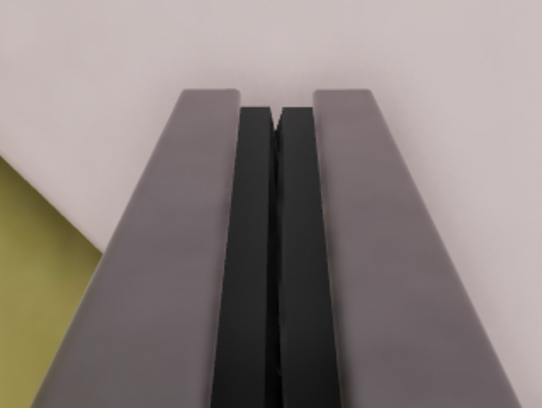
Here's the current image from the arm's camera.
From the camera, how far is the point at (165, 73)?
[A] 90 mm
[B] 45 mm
A
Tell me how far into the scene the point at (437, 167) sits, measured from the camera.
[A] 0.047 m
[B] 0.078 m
B
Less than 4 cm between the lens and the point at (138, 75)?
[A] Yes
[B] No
B
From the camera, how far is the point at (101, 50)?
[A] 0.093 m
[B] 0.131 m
A
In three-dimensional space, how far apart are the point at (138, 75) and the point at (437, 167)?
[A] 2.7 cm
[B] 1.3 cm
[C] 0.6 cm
A
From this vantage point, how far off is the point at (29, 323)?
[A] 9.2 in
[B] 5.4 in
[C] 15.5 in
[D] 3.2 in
B
